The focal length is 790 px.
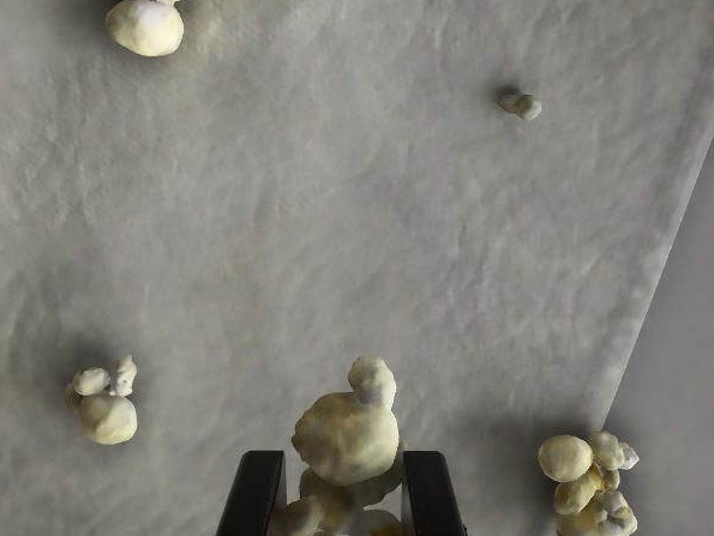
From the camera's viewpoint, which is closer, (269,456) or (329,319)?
(269,456)

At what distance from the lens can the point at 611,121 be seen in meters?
0.188

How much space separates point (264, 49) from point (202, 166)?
0.104ft

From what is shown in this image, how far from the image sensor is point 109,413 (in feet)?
0.622

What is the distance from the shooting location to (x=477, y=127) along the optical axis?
189 mm

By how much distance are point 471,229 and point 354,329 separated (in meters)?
0.038

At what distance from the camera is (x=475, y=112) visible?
189 mm

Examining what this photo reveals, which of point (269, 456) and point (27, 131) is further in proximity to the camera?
point (27, 131)

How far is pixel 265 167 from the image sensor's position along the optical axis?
7.55 inches

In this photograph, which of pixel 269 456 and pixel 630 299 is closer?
pixel 269 456

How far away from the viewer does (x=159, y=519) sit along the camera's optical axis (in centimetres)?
21.1

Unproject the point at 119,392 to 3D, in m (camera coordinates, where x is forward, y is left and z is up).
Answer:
(0.189, 0.057, -0.030)

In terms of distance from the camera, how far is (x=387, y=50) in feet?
0.611

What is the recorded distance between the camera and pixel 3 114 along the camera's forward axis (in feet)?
0.623

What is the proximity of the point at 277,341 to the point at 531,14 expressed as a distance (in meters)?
0.100

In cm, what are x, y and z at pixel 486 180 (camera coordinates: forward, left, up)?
(19.2, -3.2, 2.1)

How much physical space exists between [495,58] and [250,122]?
2.37 inches

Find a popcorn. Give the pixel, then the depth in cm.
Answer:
[591, 515], 19.7 cm
